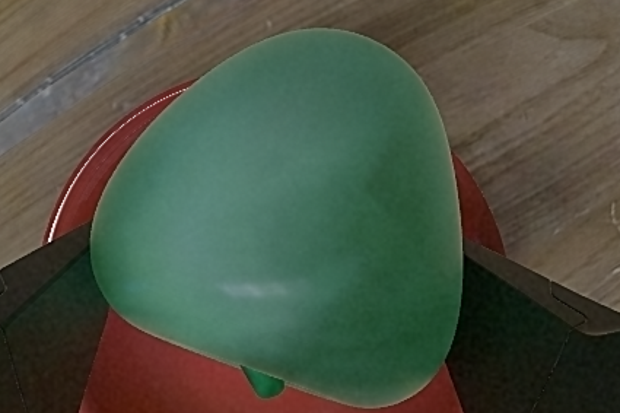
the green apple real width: 57 mm
